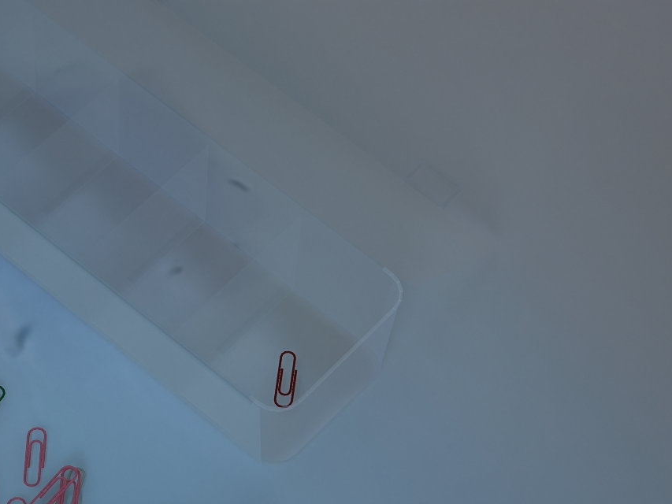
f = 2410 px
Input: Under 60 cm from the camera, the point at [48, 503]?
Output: Nope.
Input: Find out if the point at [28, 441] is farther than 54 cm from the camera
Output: Yep.
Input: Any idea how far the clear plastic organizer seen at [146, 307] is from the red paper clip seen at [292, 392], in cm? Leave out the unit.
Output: 7.9
